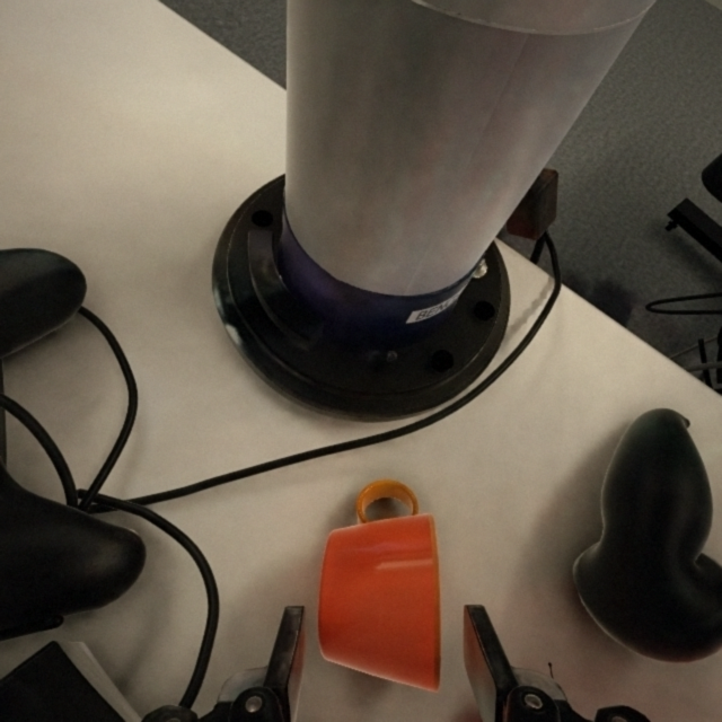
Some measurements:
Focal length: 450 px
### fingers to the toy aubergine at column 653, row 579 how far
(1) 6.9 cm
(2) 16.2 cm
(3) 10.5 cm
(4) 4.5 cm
3

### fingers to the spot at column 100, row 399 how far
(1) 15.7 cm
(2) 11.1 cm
1

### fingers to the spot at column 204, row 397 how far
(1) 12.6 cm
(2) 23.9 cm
1

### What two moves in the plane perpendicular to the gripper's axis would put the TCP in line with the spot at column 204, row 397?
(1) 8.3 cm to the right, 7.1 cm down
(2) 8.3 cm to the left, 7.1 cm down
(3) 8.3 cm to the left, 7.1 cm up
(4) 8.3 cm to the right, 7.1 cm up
3

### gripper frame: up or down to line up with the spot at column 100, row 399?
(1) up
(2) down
1

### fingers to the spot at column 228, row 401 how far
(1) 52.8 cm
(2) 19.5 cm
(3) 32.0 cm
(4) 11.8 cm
4

